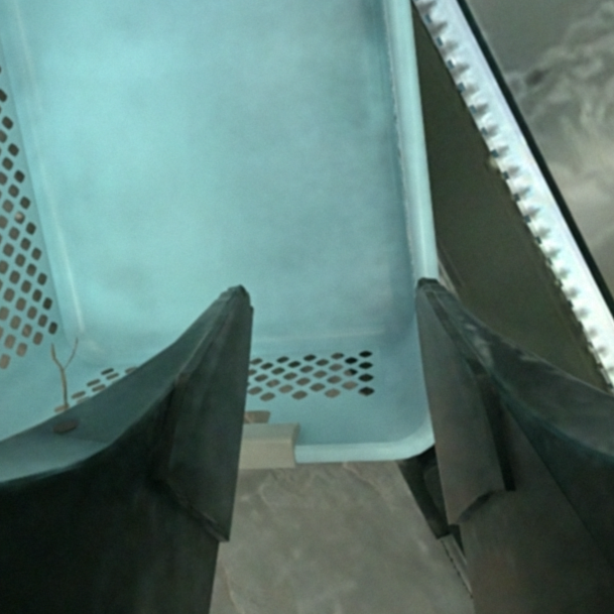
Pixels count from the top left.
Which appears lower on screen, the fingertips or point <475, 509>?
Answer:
point <475, 509>
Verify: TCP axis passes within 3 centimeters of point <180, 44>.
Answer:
no
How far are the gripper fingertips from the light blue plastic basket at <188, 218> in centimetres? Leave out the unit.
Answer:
15.8
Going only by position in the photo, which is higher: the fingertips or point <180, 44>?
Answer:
point <180, 44>
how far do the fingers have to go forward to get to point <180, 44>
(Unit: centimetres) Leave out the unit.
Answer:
16.1
